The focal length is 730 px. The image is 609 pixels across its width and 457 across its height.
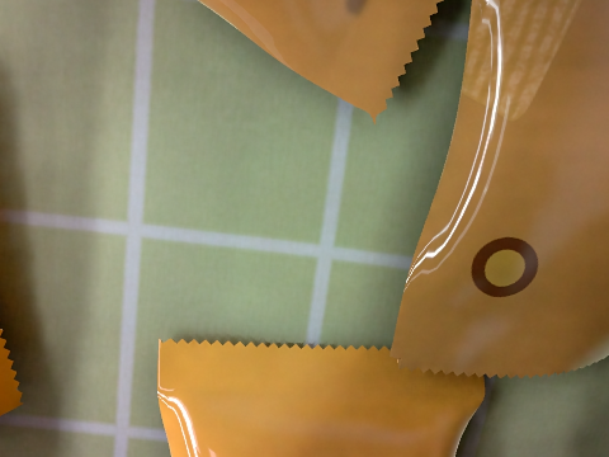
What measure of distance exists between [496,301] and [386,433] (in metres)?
0.037

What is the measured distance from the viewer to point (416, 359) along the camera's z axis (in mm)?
141

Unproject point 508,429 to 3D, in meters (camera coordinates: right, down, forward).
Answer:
(0.047, 0.046, 0.166)

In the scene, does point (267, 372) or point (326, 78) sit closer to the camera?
point (326, 78)

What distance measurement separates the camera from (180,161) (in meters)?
0.147

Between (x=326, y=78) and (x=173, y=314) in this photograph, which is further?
(x=173, y=314)

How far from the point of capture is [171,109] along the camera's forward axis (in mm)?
144

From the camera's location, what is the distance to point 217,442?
0.151m

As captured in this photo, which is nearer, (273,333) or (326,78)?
(326,78)

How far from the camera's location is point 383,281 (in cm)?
15.5

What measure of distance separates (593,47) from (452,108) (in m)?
0.030

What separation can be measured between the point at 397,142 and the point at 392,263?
0.084 feet

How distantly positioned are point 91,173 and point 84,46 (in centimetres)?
2.5

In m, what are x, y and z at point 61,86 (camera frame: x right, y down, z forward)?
(-0.047, -0.027, 0.143)

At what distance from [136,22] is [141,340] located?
6.6 centimetres

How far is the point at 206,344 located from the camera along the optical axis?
15.6 centimetres

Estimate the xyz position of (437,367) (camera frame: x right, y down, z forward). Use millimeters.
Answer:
(26, 27, 142)

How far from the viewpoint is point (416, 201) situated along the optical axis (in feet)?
0.490

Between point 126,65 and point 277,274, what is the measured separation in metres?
0.052

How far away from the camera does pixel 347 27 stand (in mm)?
131

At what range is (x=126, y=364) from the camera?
161 millimetres
